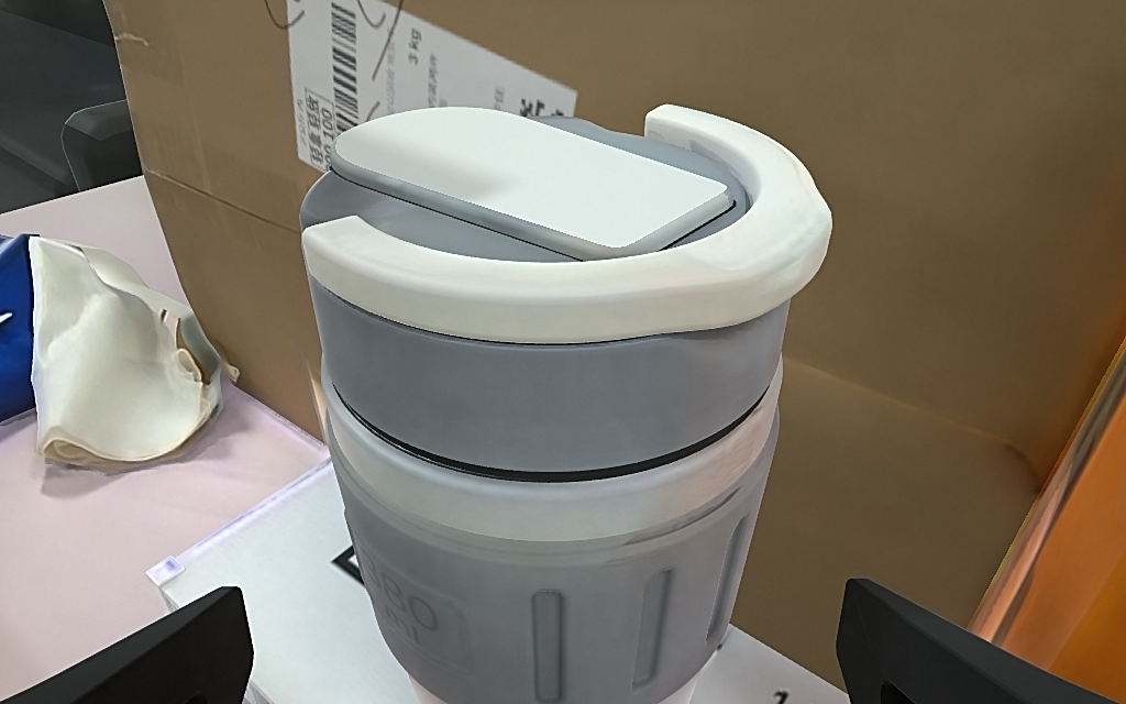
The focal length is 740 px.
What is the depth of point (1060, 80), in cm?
13.3
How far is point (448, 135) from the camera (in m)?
0.129
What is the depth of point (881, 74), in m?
0.150
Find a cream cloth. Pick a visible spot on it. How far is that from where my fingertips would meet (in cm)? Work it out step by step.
Where the fingertips would meet: at (546, 615), depth ≈ 11.2 cm
Cream cloth: at (123, 358), depth ≈ 42.2 cm
Forward = object depth − fingertip depth = 42.2 − 11.2 = 31.0 cm
Right of the fingertips ≈ -24.7 cm
Down from the fingertips ≈ -3.6 cm
Straight-line distance = √(forward² + right² + down²) = √(31.0² + (-24.7)² + (-3.6)²) = 39.8 cm
